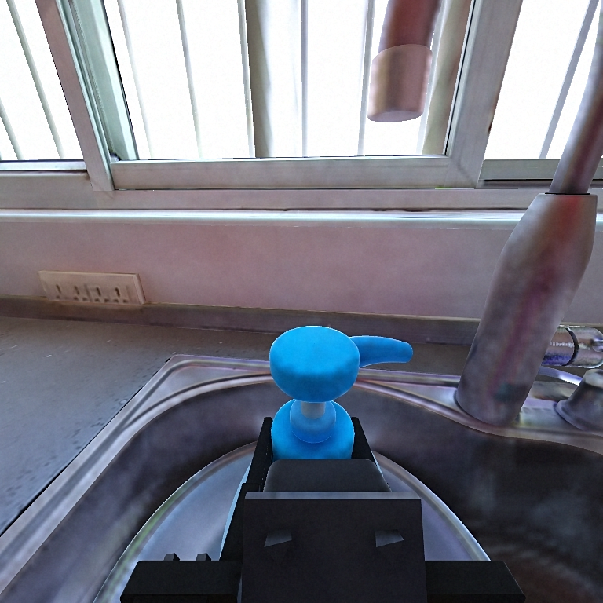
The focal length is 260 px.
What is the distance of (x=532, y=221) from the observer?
20.4cm

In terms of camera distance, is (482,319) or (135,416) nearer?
(482,319)

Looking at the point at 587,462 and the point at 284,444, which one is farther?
the point at 587,462

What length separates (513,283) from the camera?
0.714ft

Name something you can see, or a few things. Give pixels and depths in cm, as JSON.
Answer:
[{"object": "metal tap", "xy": [526, 326], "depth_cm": 22.0}, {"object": "wall socket", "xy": [60, 287], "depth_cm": 45.9}, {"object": "blue soap bottle", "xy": [306, 363], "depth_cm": 8.4}, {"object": "shiny metal cylinder", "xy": [582, 335], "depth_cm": 23.6}, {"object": "tap spout", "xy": [411, 33], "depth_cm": 10.3}, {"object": "window sash", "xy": [484, 76], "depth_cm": 37.2}]

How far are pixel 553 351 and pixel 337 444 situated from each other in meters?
0.253

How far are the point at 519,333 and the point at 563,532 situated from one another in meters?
0.239

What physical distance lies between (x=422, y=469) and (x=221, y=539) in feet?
0.817

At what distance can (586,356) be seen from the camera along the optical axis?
23.3cm

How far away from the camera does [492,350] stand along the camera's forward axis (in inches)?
9.62

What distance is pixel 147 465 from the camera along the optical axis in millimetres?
275

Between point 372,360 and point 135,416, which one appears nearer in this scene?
point 372,360

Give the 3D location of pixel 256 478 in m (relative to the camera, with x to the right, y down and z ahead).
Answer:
(-0.017, 0.065, 0.096)

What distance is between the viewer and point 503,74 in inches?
14.54

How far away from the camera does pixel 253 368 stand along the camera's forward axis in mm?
349

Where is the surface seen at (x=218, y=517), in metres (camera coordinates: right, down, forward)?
(-0.097, 0.254, 0.306)

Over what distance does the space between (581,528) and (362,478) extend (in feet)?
1.307

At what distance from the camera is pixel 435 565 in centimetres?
6.2
